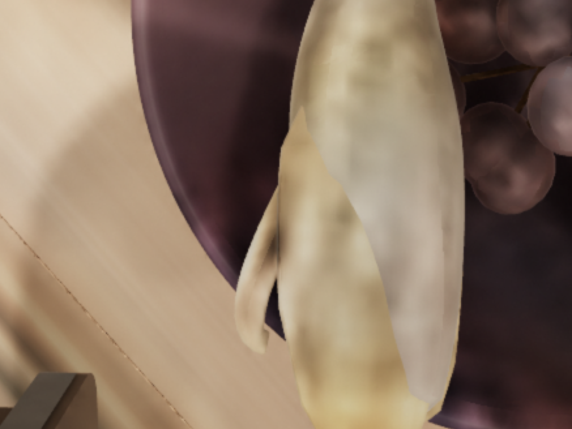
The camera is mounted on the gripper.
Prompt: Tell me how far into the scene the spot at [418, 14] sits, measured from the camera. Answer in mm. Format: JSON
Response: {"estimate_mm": 215}

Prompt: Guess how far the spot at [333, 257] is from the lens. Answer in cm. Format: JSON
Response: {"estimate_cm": 19.9}

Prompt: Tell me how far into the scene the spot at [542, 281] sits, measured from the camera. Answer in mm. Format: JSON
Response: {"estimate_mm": 245}

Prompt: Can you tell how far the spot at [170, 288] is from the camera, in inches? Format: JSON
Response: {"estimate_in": 11.6}

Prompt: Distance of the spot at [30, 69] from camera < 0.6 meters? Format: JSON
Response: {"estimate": true}

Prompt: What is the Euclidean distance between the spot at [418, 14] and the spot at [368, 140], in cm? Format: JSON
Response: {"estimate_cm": 2.9}

